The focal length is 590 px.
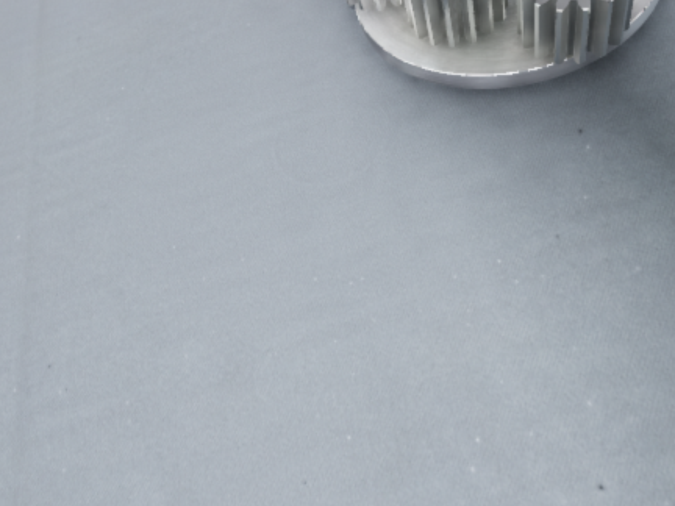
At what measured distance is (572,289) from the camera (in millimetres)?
186

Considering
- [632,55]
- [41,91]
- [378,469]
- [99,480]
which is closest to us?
[378,469]

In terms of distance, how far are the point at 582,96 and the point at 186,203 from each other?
0.542ft

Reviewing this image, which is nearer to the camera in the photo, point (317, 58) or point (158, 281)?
point (158, 281)

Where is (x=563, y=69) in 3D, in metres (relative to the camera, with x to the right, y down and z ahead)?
(0.089, -0.072, 0.226)

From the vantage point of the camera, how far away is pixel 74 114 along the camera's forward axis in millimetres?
305

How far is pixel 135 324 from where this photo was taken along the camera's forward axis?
230mm

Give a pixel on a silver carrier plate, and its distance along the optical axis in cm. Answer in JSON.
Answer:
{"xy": [467, 66], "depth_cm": 23.5}

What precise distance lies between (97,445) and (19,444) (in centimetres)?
3.2

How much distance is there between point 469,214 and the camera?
0.692 feet

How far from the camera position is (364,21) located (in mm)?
266

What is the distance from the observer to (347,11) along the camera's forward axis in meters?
0.28

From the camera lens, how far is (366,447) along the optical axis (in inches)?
7.15

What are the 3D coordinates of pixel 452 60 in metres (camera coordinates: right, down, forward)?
(0.047, -0.079, 0.239)

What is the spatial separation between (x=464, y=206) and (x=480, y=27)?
0.270ft

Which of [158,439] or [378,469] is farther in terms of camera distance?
[158,439]

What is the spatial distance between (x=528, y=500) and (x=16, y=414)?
18.3cm

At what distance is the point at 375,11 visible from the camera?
26.7 cm
